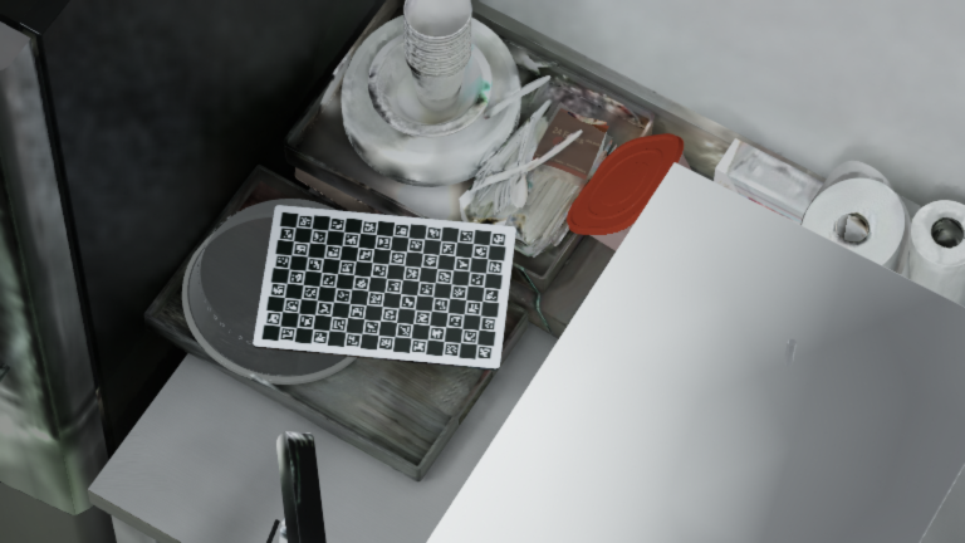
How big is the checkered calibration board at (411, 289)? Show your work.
Actual size: about 30.0 cm
Edge pixels: (264, 276), (507, 298)
Size in pixels = sqrt((507 - 264)^2 + (298 - 276)^2) = 244 px
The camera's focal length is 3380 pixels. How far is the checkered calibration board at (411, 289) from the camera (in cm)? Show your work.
Depth = focal length * actual size / size in pixels = 3380 * 30.0 / 244 = 415.6 cm
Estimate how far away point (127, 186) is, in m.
3.945
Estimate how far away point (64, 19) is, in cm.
355.5
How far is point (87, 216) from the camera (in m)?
3.877
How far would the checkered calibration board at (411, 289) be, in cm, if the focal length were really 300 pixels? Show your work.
Depth = focal length * actual size / size in pixels = 300 * 30.0 / 244 = 36.9 cm
